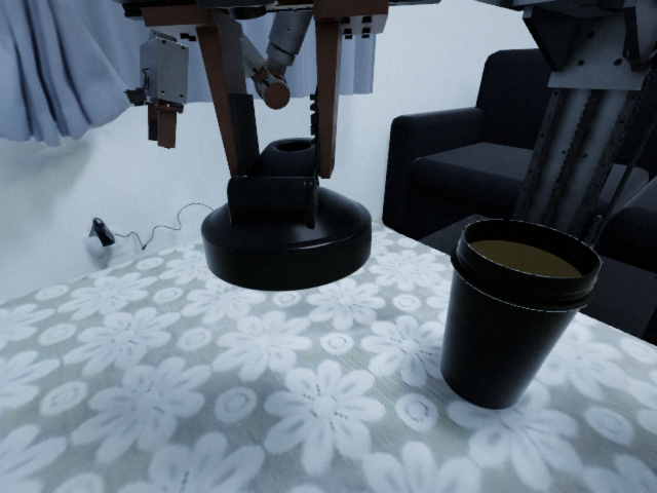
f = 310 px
Lengthwise, the black cup near (495,339) comes in at around 14.3 centimeters.
A grasp on the black lid near (301,239) requires a jaw opening of about 7.2 centimeters.
The image puts the black cup near (495,339) at a depth of 20.8 centimeters.
The distance between the camera and the black power adapter near (97,223) comes out to 88.6 centimeters.
